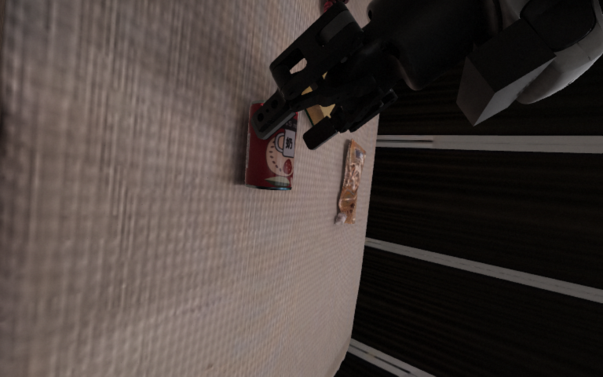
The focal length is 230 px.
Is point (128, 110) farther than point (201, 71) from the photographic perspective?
No

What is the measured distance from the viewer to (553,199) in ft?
2.766

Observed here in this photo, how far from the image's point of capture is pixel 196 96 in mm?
197

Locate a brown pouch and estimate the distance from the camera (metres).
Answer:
(351, 179), 0.500 metres

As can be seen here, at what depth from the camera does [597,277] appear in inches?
35.22

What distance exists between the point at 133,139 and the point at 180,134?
35mm

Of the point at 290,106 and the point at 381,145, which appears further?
the point at 381,145

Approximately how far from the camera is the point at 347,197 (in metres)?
0.504

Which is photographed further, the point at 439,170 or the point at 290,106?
the point at 439,170

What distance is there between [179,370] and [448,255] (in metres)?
1.279

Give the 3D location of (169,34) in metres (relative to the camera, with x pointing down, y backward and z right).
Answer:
(-0.114, -0.173, -0.098)

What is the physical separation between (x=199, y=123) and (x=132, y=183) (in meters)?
0.072

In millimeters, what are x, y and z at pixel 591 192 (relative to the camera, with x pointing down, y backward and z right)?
(12, -782, 969)

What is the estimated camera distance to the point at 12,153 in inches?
4.66

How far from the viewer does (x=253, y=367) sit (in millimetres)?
312

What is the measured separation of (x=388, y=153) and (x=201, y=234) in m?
0.993

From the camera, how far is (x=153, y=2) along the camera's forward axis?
162mm

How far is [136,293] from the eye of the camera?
0.174 m
